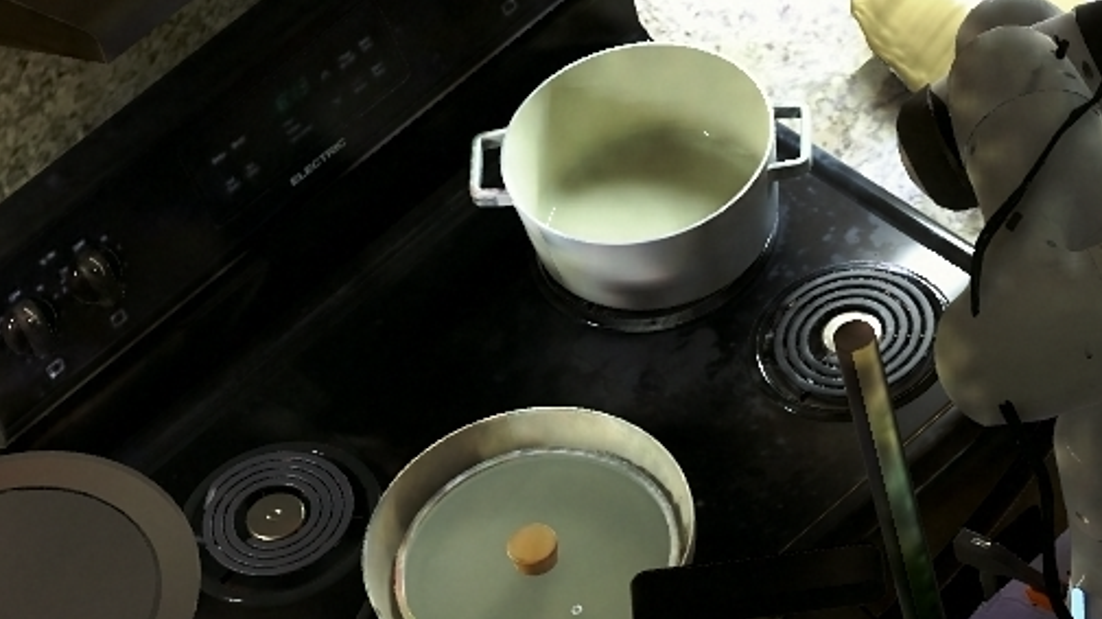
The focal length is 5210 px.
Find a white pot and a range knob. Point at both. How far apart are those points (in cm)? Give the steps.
White pot: pixel (584, 171), depth ~ 475.0 cm
Range knob: pixel (22, 331), depth ~ 446.4 cm
Gap across the image ~ 50.8 cm
Depth gap = 475.0 - 446.4 = 28.6 cm
Total distance = sqrt(gap across the image**2 + depth gap**2) = sqrt(50.8**2 + 28.6**2) = 58.3 cm
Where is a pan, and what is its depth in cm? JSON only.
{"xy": [405, 506], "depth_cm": 450.8}
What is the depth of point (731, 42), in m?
4.932
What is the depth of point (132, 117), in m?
4.528
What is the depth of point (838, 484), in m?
4.479
